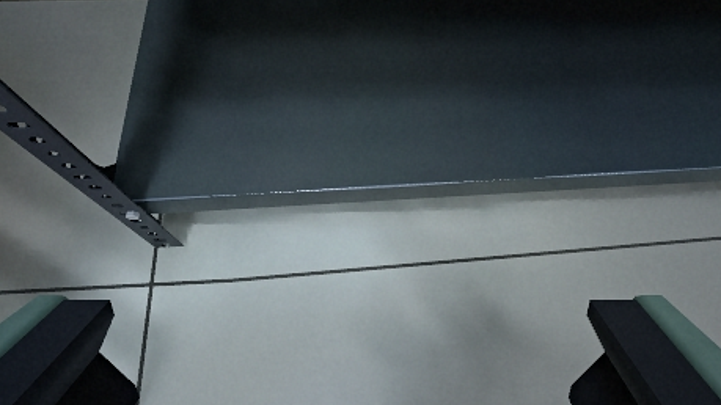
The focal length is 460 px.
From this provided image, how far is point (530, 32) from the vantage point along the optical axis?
1.795ft

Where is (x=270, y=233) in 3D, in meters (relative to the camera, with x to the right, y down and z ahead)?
(-0.108, 0.038, 0.567)

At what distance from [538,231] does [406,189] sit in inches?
8.02

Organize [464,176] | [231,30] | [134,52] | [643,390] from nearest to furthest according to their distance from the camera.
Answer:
1. [643,390]
2. [464,176]
3. [231,30]
4. [134,52]

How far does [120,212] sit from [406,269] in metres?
0.312

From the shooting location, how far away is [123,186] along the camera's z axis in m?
0.470

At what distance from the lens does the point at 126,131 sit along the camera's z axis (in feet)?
1.633

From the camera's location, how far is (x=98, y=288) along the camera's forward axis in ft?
1.782

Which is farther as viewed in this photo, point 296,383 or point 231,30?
point 231,30

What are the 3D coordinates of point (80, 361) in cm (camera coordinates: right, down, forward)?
(-4.2, 2.4, 7.1)

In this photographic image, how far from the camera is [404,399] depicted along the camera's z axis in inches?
19.04

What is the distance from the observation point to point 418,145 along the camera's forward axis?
0.484 meters

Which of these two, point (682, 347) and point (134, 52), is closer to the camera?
point (682, 347)

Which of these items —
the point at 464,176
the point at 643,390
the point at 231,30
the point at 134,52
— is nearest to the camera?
the point at 643,390

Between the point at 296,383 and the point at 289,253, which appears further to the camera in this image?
the point at 289,253

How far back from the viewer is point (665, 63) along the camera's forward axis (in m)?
0.524

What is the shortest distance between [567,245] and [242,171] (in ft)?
1.295

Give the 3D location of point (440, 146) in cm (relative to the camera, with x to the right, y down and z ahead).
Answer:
(8.7, -5.9, 48.2)

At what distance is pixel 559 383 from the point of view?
485 millimetres

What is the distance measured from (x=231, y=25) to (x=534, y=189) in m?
0.402

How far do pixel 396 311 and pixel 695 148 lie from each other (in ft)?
1.228

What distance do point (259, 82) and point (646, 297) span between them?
50.1 centimetres

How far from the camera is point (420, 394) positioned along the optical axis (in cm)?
48.5
